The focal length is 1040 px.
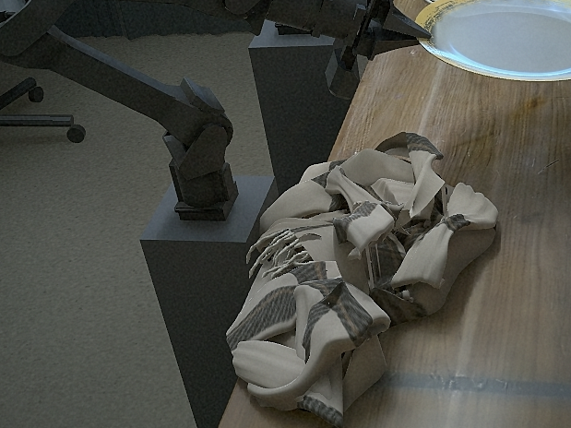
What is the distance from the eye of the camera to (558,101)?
4.552 ft

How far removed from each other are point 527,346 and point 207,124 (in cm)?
44.9

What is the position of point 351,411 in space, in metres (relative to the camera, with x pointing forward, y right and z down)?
(0.997, 0.064, 0.190)

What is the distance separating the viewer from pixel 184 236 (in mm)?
1278

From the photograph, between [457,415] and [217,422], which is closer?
[457,415]

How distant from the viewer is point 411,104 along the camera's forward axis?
4.727 feet

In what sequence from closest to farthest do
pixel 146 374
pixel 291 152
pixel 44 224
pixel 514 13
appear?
pixel 514 13 → pixel 291 152 → pixel 146 374 → pixel 44 224

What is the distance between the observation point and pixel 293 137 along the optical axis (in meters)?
1.756

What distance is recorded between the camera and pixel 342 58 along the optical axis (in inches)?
49.30

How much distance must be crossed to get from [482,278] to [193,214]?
0.378m

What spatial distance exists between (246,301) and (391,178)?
0.764 ft

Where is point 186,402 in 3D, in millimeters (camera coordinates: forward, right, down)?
(2270, -216, 413)

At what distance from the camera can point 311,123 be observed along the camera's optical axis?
1.729m

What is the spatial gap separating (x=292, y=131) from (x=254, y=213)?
0.478 meters

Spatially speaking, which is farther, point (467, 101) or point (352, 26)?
point (467, 101)

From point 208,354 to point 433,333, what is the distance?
415mm

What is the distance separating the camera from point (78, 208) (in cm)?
296.7

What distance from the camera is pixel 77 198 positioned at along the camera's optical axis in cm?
301.2

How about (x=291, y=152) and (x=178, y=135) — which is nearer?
(x=178, y=135)

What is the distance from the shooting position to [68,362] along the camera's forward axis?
243.8 centimetres

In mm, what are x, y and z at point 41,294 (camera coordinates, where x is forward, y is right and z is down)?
(2669, -629, 208)

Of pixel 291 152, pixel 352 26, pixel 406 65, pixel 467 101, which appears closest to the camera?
pixel 352 26

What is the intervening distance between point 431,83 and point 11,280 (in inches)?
63.27
